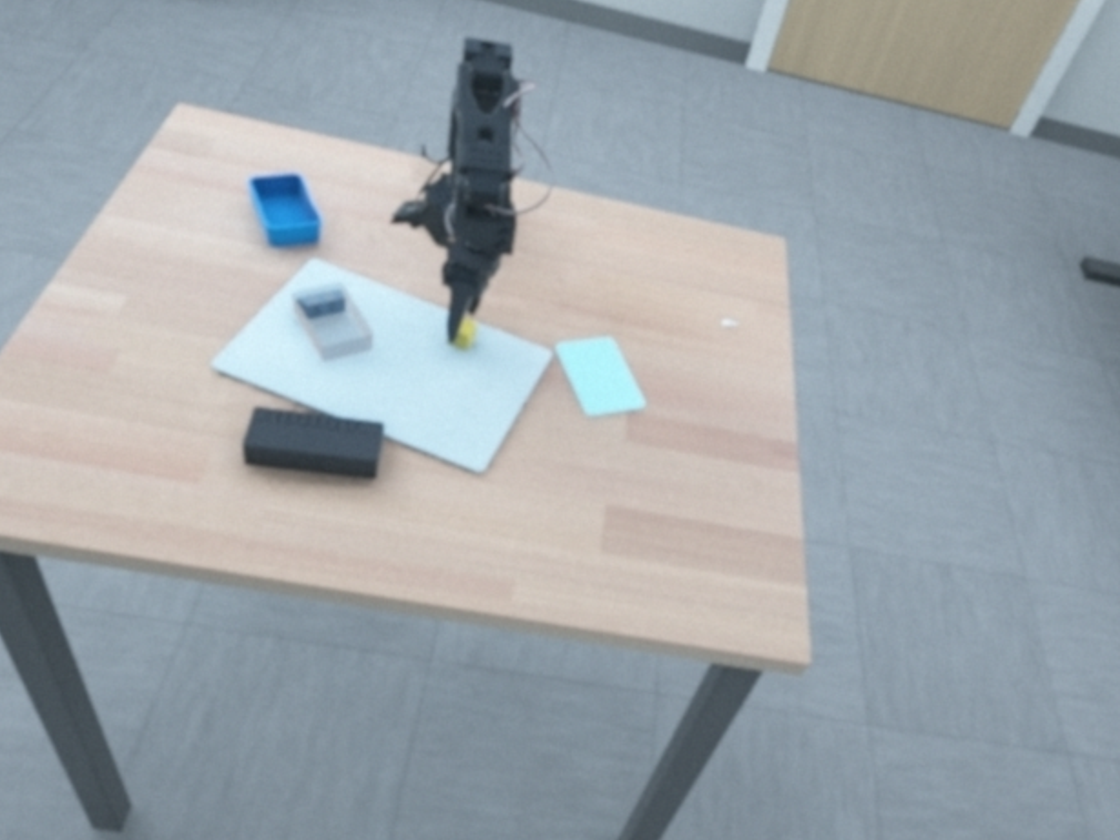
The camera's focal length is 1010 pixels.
Q: In the real world, how long is the black box at column 345, row 454?
A. 0.187m
B. 0.124m
C. 0.082m
D. 0.055m
A: B
Q: narrower than 0.03m, the black box at column 345, row 454?
A. Yes
B. No
A: B
Q: What does the clear plastic container measure across?
A. 0.030m
B. 0.062m
A: B
Q: How broad is the blue rectangular bin?
A. 0.034m
B. 0.137m
C. 0.276m
D. 0.068m
A: D
